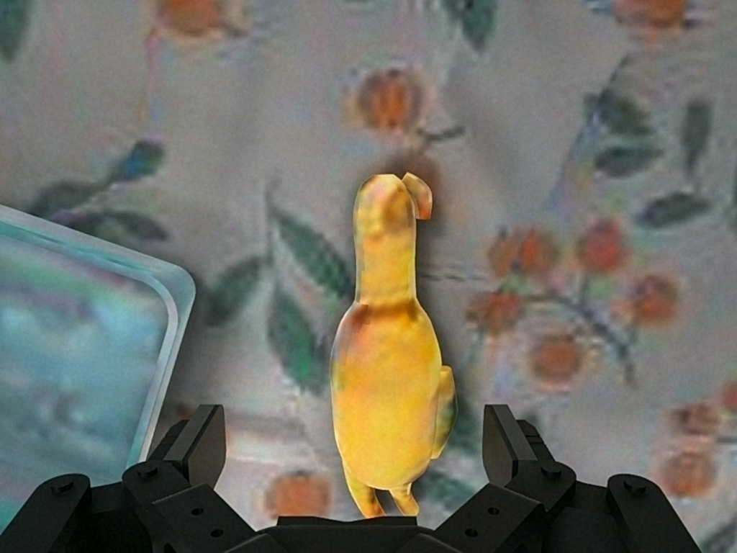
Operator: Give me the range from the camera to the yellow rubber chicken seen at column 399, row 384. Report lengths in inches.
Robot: 7.7 inches.
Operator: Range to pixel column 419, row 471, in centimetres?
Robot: 21.1 centimetres.
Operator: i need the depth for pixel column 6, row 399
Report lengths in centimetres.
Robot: 23.5 centimetres.
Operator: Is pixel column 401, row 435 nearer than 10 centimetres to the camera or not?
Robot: No.
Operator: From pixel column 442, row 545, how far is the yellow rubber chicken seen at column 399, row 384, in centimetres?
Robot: 9.2 centimetres.
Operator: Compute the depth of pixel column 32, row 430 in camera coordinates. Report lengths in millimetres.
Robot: 238 millimetres.
